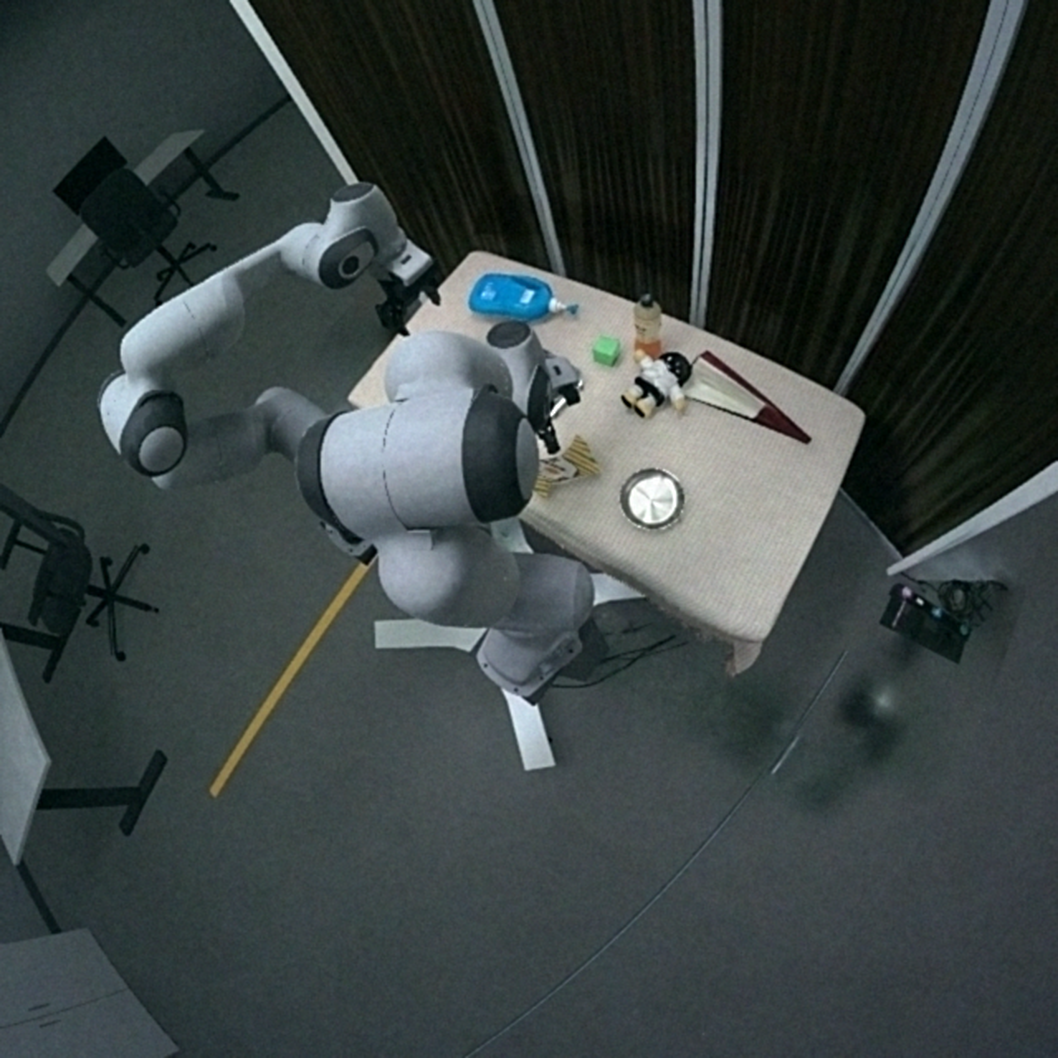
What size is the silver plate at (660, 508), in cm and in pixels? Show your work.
True size ≈ 14.0 cm
Edge pixels: (620, 499), (686, 499)
Size in the image = 686 − 620 = 66 px
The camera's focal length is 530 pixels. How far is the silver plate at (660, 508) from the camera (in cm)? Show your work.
Distance = focal length × true size ÷ size in the image = 530 × 14.0 ÷ 66 = 112.4 cm
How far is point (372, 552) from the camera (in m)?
1.18
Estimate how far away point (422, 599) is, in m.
0.45
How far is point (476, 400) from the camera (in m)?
0.41
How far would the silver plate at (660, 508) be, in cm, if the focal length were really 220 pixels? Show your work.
Distance = focal length × true size ÷ size in the image = 220 × 14.0 ÷ 66 = 46.7 cm
